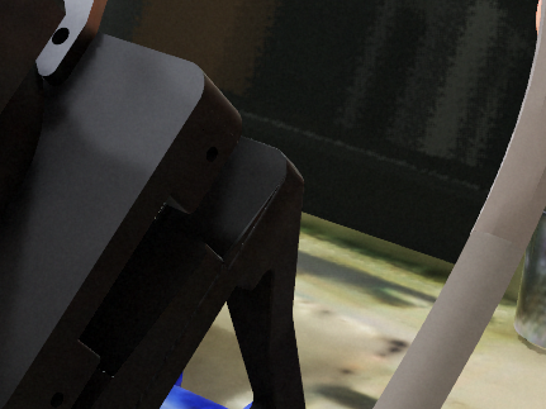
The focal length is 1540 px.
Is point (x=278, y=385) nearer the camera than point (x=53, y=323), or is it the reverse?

Point (x=53, y=323).

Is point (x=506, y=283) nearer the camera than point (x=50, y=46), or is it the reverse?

Point (x=506, y=283).

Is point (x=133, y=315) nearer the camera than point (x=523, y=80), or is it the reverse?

Point (x=133, y=315).

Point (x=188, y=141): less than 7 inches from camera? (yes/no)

No.

